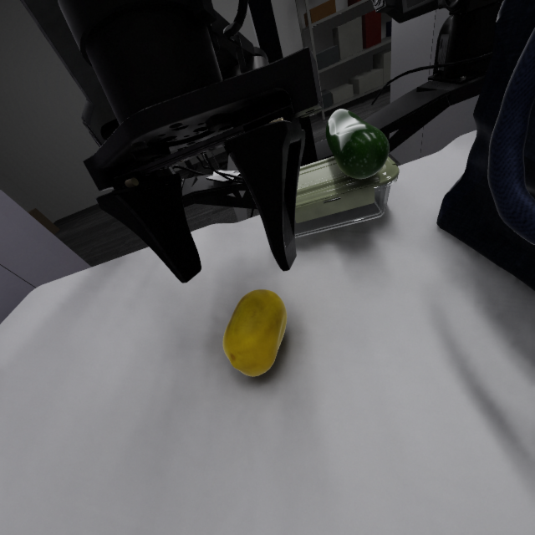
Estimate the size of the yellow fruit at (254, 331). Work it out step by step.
Physical size ≈ 6.5 cm
Edges: (240, 370), (269, 290)
Size in pixels = √((269 − 240)² + (370 − 290)²) = 85 px
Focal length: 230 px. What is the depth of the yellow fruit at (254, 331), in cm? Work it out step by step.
Distance from the camera = focal length × physical size ÷ size in pixels = 230 × 6.5 ÷ 85 = 17.6 cm
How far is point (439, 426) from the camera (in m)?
0.130
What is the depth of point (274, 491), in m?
0.133
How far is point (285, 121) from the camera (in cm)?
9.1
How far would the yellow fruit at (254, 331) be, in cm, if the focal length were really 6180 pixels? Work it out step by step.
Distance from the camera = focal length × physical size ÷ size in pixels = 6180 × 6.5 ÷ 85 = 472.6 cm
